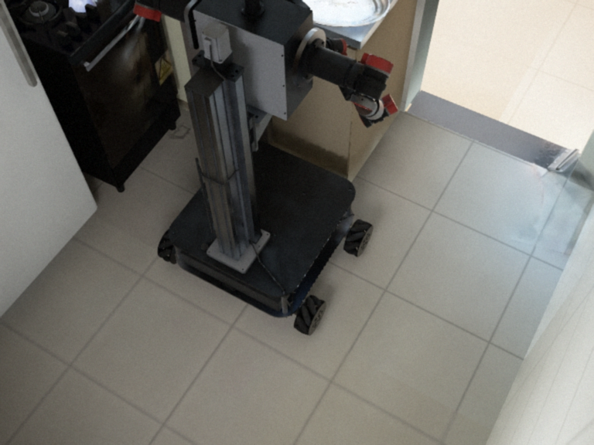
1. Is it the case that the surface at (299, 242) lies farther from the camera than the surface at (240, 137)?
Yes.
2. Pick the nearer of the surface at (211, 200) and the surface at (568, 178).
The surface at (211, 200), I think.
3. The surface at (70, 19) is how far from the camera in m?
Approximately 2.49 m.
